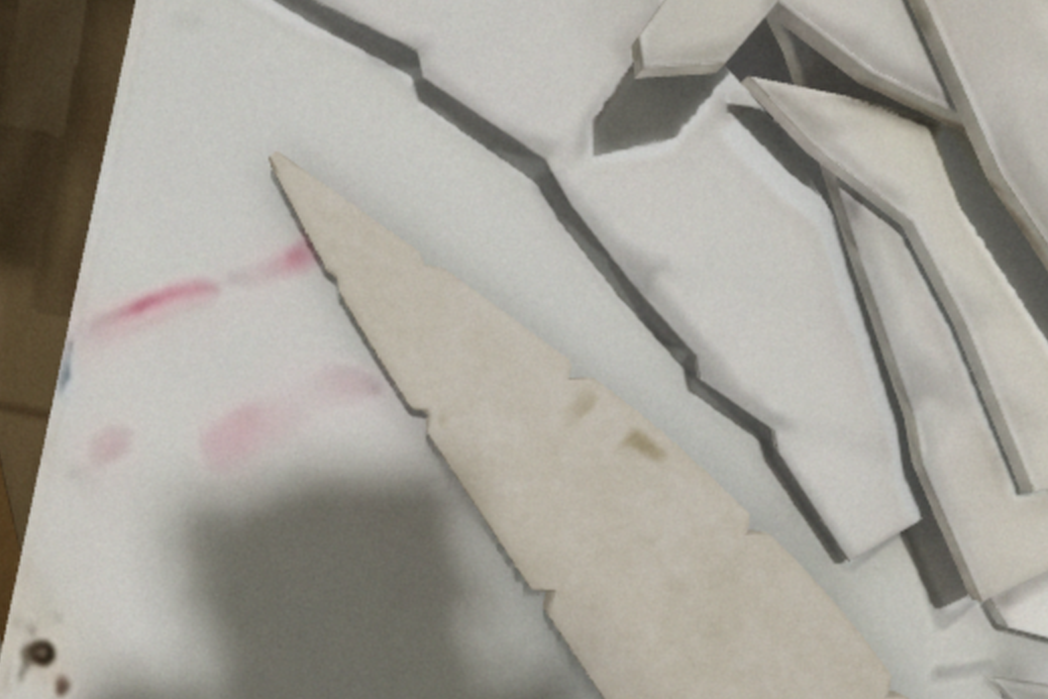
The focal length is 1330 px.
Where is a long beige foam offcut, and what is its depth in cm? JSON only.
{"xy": [639, 590], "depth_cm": 31.7}
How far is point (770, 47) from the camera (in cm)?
30.5
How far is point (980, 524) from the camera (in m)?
0.301
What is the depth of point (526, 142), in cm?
30.7
